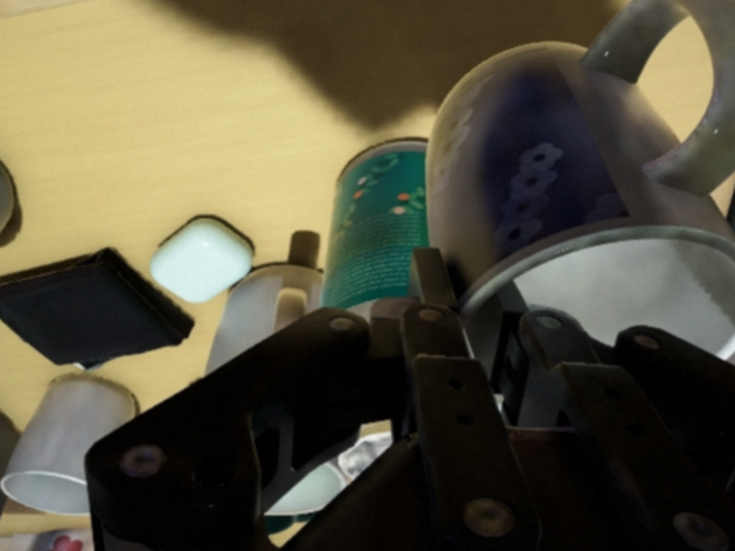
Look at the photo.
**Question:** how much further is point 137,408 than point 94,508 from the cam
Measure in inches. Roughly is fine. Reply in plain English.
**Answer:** Taking point 94,508 as the reference, point 137,408 is farther away by 17 inches.

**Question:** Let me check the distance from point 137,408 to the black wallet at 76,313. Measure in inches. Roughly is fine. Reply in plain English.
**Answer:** The distance from point 137,408 to the black wallet at 76,313 is 6 inches.

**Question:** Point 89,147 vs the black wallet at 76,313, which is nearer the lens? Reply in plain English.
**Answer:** Of point 89,147 and the black wallet at 76,313, the shallower in depth is point 89,147.

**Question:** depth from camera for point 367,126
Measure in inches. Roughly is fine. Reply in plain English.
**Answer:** From the lens, point 367,126 is about 12 inches away.

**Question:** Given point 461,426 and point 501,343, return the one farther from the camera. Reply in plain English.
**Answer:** Comparing point 461,426 with point 501,343, the object at greater depth is point 501,343.

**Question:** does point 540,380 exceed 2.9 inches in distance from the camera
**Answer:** yes

